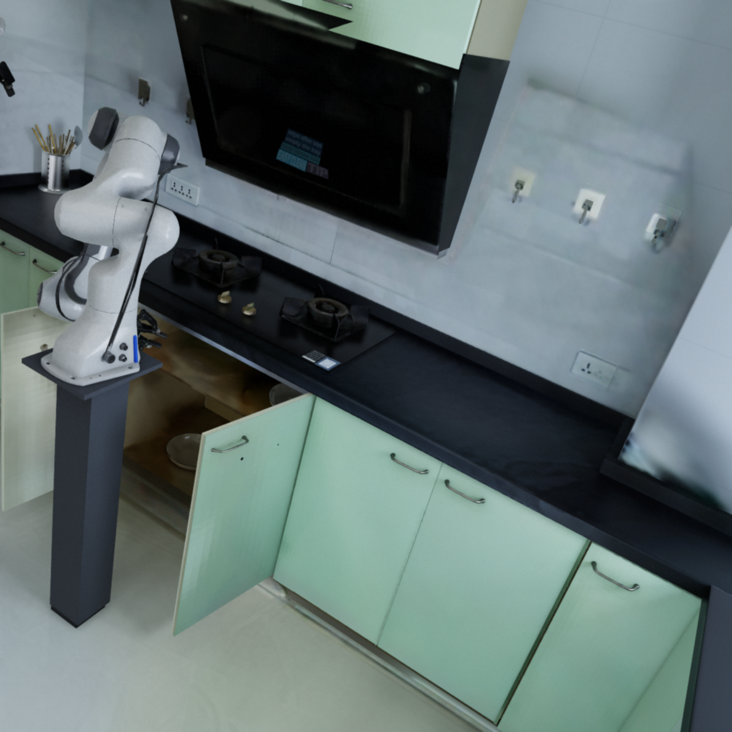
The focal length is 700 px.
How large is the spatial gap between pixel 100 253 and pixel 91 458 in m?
0.52

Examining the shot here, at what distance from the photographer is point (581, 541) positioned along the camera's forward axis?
161.3 centimetres

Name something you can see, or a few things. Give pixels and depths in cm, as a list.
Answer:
- burner grate (294,307): 210.2 cm
- pale green cabinet door (222,545): 186.9 cm
- white wall socket (587,364): 201.3 cm
- black range hood (390,158): 188.9 cm

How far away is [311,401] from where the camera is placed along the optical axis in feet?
6.15

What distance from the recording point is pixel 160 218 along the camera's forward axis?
148.5 cm

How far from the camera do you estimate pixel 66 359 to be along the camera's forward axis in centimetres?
153.6

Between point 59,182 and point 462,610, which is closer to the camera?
point 462,610

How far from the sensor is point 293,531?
6.780ft

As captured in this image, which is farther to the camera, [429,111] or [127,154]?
[429,111]

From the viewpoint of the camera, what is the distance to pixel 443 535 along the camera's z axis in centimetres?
180.3

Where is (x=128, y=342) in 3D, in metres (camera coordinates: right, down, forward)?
(-0.547, -0.053, 1.603)

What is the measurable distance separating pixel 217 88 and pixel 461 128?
78.1 cm

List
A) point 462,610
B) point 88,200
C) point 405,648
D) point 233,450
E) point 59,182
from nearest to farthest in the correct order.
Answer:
point 88,200, point 233,450, point 462,610, point 405,648, point 59,182

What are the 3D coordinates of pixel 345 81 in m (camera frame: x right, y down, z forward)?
(-0.054, -0.740, 1.810)

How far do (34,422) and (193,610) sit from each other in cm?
74.4

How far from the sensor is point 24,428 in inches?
81.42

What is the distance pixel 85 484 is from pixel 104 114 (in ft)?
2.92

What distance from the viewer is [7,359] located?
6.268 ft
